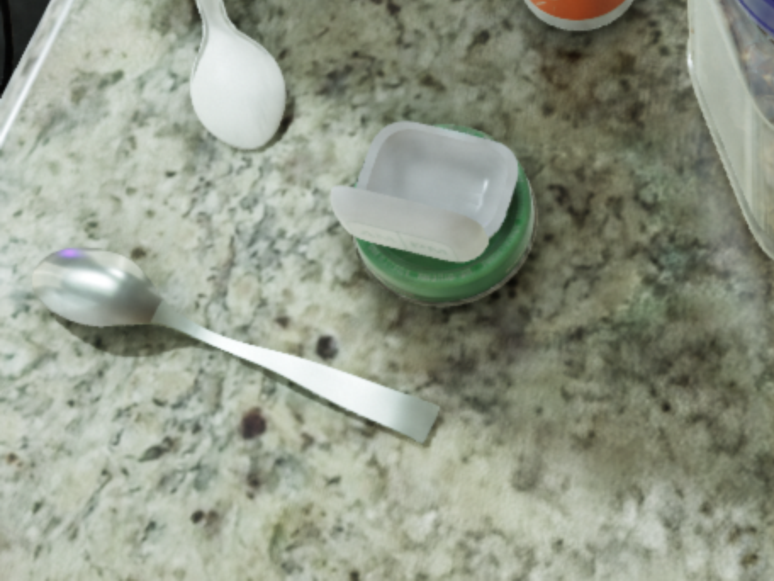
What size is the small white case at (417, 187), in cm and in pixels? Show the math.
Real span ~ 6.0 cm
Endpoints: (359, 173), (507, 210)
Span in pixels = sqrt((507 - 359)**2 + (210 - 173)**2) = 153 px
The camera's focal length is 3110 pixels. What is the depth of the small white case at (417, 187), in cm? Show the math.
Depth = focal length * real span / span in pixels = 3110 * 6.0 / 153 = 122.0 cm
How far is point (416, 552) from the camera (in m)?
1.17
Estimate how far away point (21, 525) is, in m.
1.18
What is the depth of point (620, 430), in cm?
119.2
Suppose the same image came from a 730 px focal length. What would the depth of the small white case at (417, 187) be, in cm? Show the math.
Depth = focal length * real span / span in pixels = 730 * 6.0 / 153 = 28.6 cm
